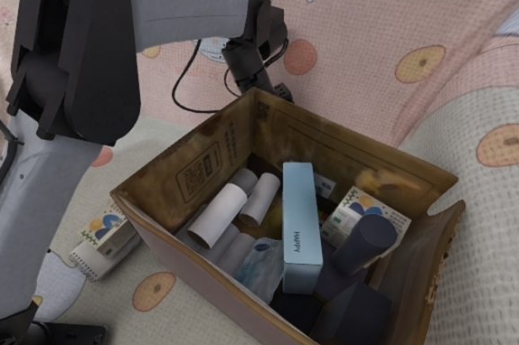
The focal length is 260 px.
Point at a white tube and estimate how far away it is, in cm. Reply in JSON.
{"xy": [250, 209], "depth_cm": 42.1}
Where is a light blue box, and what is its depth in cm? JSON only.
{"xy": [301, 244], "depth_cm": 29.2}
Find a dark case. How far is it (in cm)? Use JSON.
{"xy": [342, 321], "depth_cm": 23.9}
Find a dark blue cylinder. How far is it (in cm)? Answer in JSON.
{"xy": [379, 228], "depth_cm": 29.6}
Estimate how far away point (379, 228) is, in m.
0.297
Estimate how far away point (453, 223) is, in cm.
24.8
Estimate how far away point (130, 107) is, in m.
0.234
